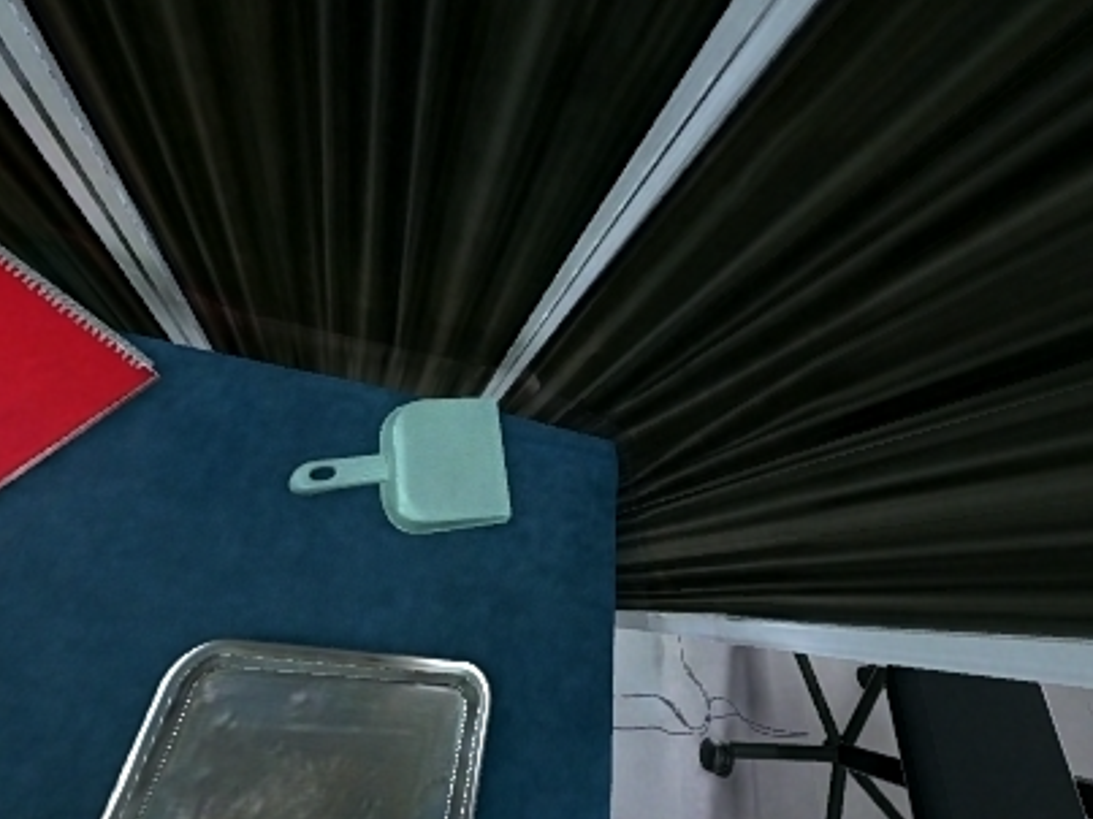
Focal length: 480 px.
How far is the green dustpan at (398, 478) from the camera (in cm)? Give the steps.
Real span ~ 11.7 cm
Edges: (390, 415), (405, 531)
Span in pixels = sqrt((405 - 390)**2 + (531 - 415)**2) = 117 px
Depth = focal length * real span / span in pixels = 480 * 11.7 / 117 = 48.0 cm
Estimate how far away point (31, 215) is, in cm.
52.2
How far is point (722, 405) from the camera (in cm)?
52.8
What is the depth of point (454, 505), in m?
0.490
